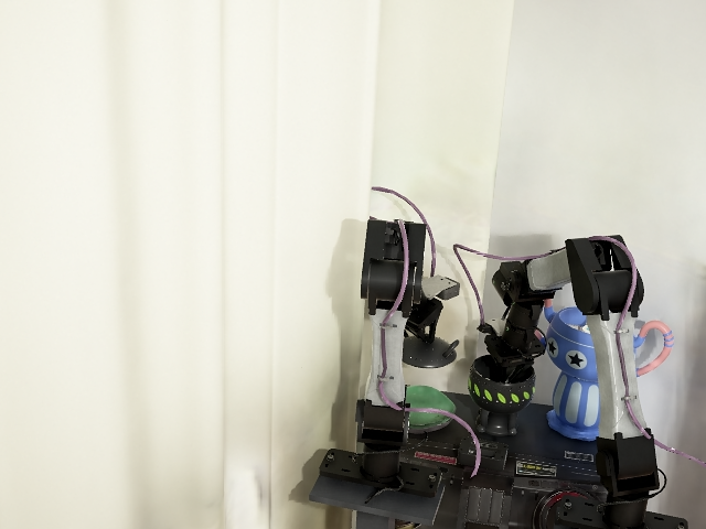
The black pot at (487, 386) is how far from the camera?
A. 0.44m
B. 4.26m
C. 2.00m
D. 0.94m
C.
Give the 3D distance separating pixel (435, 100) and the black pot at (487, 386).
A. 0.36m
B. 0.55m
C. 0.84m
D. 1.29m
B.
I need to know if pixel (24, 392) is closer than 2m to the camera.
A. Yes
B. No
A.
